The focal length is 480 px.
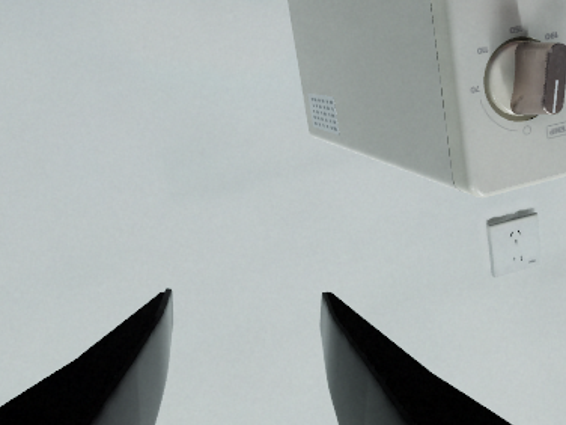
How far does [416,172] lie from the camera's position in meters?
0.287

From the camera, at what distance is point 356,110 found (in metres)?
0.331

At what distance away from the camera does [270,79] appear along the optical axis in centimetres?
64.6

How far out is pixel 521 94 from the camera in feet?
0.760

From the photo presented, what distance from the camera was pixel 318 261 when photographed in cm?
75.3

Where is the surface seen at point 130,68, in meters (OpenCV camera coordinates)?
(-0.202, -0.189, 0.578)

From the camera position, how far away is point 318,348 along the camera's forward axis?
0.796 m

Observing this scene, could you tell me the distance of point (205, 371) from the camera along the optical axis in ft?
2.438

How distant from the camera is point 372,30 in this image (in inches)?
11.03

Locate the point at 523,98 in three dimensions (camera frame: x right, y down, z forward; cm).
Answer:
(10.4, -5.5, 23.2)

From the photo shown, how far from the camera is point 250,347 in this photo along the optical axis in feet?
2.482

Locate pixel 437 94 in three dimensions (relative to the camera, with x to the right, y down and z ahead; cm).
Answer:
(7.2, -6.1, 24.5)
